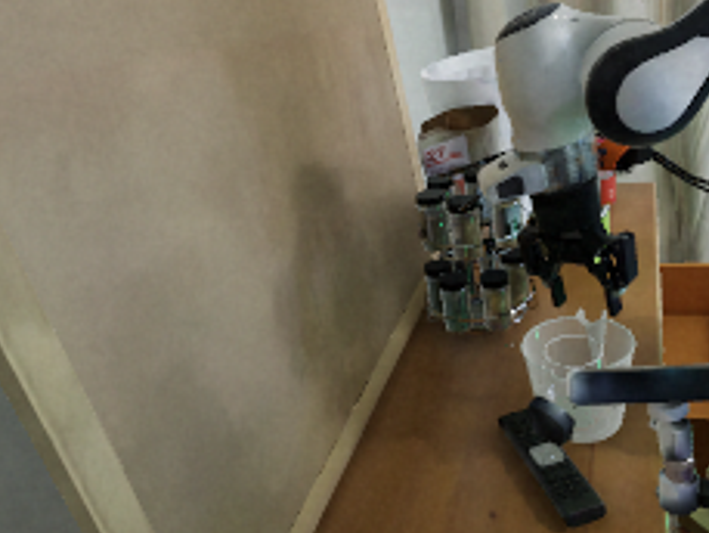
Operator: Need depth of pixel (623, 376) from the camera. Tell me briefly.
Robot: Approximately 634 millimeters.
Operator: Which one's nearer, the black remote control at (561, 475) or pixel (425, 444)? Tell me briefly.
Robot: Closer: the black remote control at (561, 475)
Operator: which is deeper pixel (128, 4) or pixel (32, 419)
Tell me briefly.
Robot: Pixel (128, 4), by depth.
